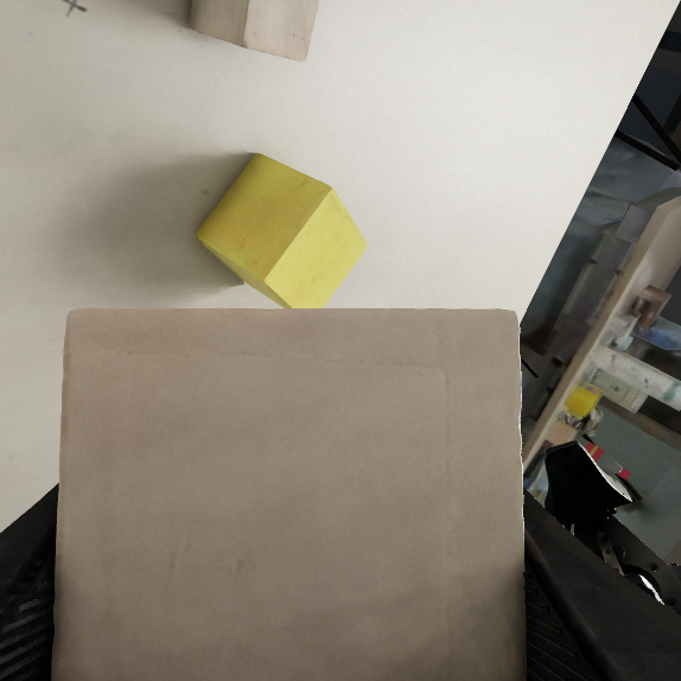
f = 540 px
I'd like the distance from the camera to the largest light wooden cube at (366, 451). (in m) Just the number.
Answer:
0.092
Going by depth from the camera, is the yellow cube at (294, 242) the nearer one relative to the surface at (183, 420)? Yes or no?
Answer:
no
How far apart are the surface at (101, 318) and the largest light wooden cube at (366, 451) in real space, point to point (m)? Just the number.
Answer:
0.051
Depth of the surface at (215, 272) from the viewer (m)? Just the number.
Answer:
0.327
If I'm looking through this camera, how far away is the surface at (97, 381) (m)? Just the number.
Answer:
0.091
Tell me the distance between the yellow cube at (294, 242) and the surface at (165, 541). (in m) Just the number.
Answer:
0.204
What's the distance to the surface at (557, 673) from the camera position (m)? Just the number.
Answer:
0.079
